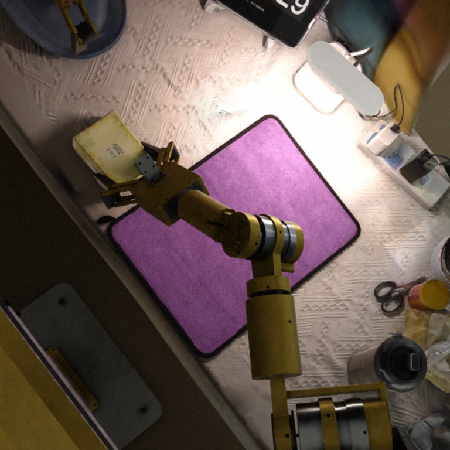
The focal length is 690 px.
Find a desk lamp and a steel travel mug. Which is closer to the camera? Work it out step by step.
Desk lamp: at (331, 68), depth: about 109.2 cm
Steel travel mug: at (356, 363), depth: about 120.3 cm
Comparison: 109.2 < 120.3
Closer: desk lamp
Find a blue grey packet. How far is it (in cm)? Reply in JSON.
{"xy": [430, 422], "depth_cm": 124.7}
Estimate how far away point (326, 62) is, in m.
1.09
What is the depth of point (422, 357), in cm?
111.7
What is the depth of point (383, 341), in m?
1.13
